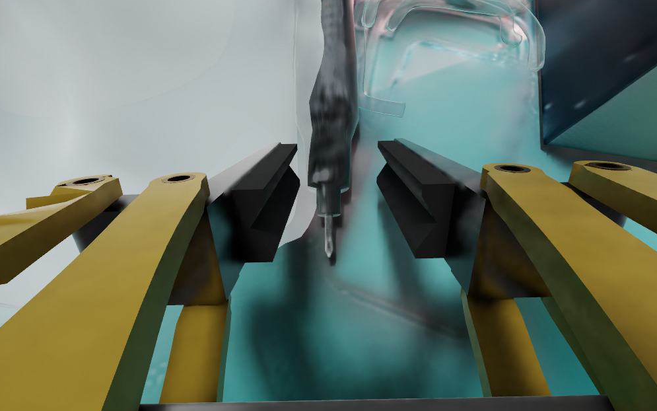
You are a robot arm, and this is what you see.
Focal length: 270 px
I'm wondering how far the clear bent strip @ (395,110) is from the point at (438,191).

9.4 cm.

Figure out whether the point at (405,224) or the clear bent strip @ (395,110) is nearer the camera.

The point at (405,224).

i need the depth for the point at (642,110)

12.0 cm.

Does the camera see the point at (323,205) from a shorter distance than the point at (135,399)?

No.

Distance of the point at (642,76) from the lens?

10.6 cm.

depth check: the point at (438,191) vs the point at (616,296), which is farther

The point at (438,191).

